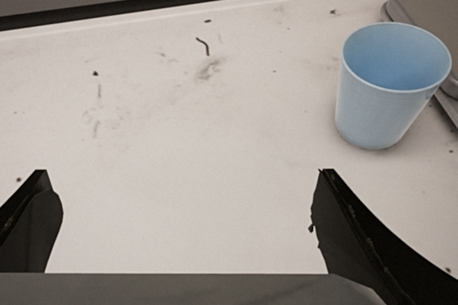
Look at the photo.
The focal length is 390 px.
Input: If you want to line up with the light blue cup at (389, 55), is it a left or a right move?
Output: right
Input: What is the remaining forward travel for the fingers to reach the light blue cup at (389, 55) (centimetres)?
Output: 19.1 cm
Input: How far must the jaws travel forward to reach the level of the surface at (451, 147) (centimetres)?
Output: 14.6 cm
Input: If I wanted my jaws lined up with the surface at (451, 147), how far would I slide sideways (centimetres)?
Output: 21.6 cm right
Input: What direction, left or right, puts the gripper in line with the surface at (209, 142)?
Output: right
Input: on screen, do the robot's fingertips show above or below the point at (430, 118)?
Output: below
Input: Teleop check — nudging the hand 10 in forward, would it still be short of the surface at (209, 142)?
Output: nope
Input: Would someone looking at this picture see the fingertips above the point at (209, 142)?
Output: nope
